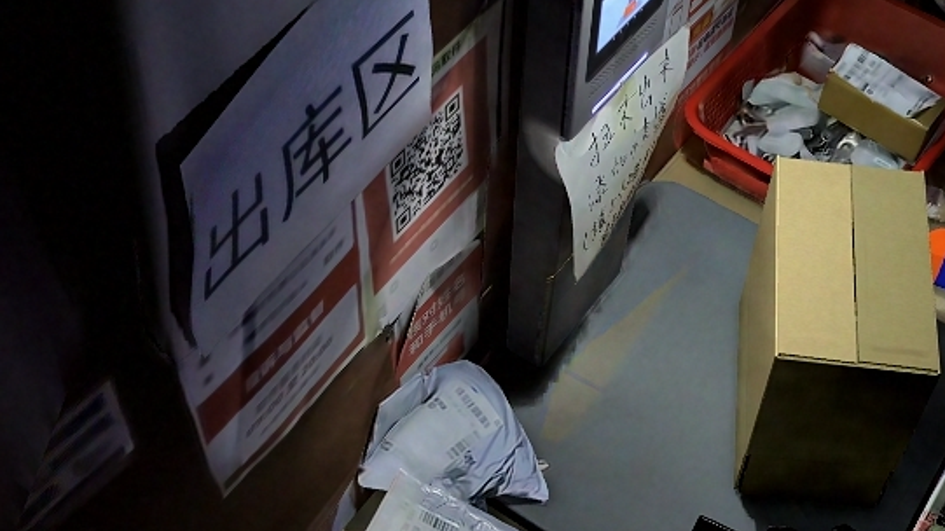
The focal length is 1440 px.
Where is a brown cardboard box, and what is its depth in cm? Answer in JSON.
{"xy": [800, 439], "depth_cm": 144.3}
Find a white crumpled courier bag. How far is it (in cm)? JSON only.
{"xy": [463, 432], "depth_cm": 149.7}
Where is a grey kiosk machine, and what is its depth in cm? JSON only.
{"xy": [605, 89], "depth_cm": 135.0}
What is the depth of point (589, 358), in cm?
163.5
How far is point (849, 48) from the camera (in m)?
1.832
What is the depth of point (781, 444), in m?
1.454
